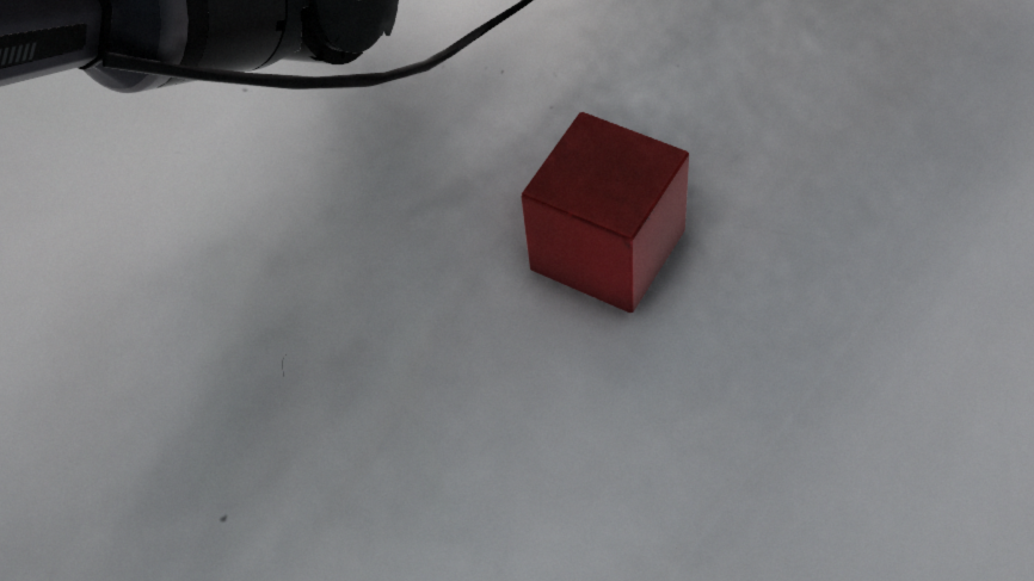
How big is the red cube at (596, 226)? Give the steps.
Real size ≈ 6.9 cm
Endpoints: (570, 287), (637, 132)
Size in pixels = √((637 − 570)² + (287 − 132)²) = 169 px
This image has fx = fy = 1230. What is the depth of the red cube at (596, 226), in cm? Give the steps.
Distance from the camera = focal length × real size / size in pixels = 1230 × 6.9 / 169 = 50.2 cm
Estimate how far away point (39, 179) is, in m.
0.58
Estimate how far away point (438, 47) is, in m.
0.60
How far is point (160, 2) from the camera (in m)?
0.40
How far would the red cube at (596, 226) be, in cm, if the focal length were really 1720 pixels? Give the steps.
Distance from the camera = focal length × real size / size in pixels = 1720 × 6.9 / 169 = 70.2 cm
